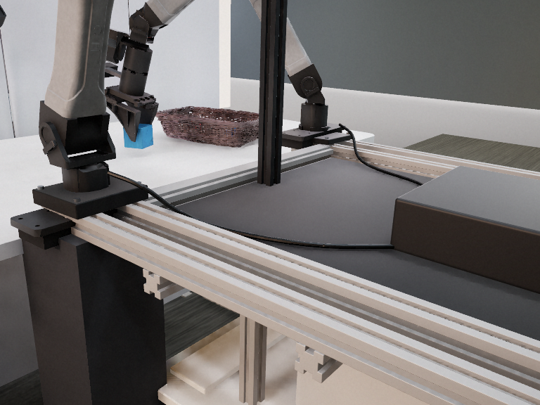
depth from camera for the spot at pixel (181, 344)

174.7 cm

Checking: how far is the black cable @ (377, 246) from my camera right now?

63.6 cm

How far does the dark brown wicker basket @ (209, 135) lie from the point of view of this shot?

132.9 cm

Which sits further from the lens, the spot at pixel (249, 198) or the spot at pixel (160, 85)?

the spot at pixel (160, 85)

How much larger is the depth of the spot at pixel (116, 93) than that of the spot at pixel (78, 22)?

53.0 cm

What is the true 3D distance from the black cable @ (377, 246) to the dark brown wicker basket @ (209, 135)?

79.0 cm

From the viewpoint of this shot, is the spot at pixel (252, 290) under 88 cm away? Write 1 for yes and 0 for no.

1

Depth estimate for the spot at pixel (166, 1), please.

106.3 cm

